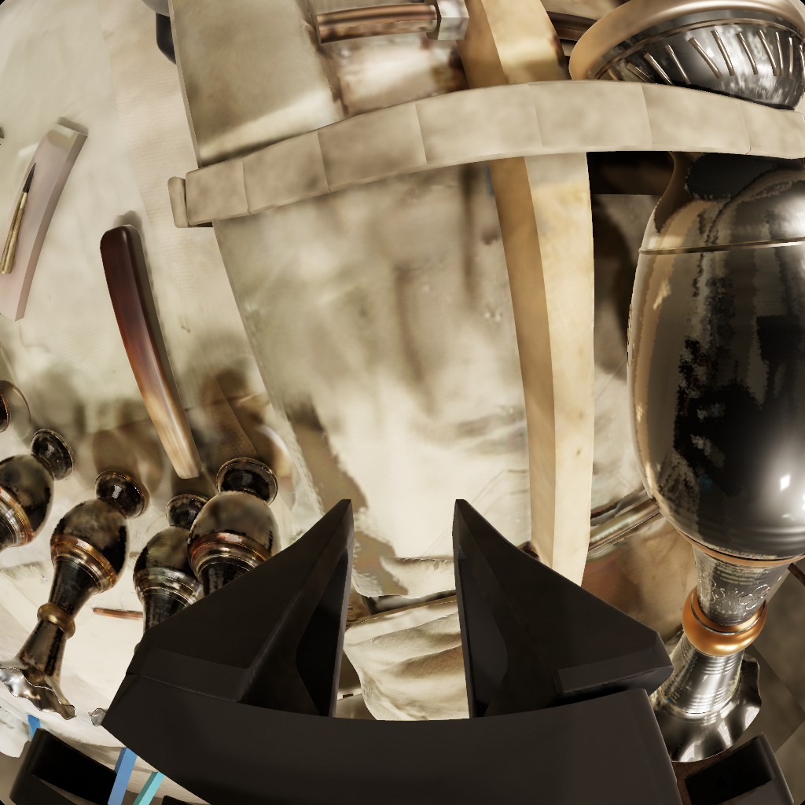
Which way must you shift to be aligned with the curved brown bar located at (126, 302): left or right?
left

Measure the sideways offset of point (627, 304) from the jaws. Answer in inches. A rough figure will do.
right 4

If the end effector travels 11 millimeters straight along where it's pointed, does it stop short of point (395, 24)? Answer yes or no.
Yes

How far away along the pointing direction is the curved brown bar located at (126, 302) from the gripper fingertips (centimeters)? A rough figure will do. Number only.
22

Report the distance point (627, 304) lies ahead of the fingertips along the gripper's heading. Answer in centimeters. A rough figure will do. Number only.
5

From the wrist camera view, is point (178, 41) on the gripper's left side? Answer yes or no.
Yes

